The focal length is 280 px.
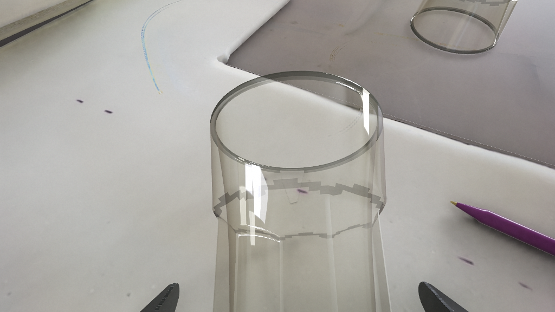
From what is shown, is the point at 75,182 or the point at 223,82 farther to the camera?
the point at 223,82

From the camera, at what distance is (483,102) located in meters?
0.237

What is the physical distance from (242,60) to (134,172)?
0.488 ft

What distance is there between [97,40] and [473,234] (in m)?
0.347

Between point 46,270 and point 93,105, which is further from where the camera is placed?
point 93,105

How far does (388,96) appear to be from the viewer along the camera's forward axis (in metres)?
0.243

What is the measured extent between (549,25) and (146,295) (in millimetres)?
453

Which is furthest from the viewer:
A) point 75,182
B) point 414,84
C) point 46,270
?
point 414,84

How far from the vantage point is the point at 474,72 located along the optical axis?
26.0cm

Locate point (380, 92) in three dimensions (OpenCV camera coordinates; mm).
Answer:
(90, -56, 246)

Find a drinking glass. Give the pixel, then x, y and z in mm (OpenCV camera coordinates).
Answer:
(311,224), at (11, 22, 91)

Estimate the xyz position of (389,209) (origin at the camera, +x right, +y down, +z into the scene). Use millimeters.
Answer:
(67, 32, 169)

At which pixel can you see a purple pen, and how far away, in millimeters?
(491, 220), 156 millimeters

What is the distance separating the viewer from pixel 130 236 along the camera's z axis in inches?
6.30

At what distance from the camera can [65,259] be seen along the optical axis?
0.153 meters

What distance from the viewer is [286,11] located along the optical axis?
0.328 m

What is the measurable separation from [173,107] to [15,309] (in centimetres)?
14.8

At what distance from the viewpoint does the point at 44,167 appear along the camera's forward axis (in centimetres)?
18.7

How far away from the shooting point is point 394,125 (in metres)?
0.208
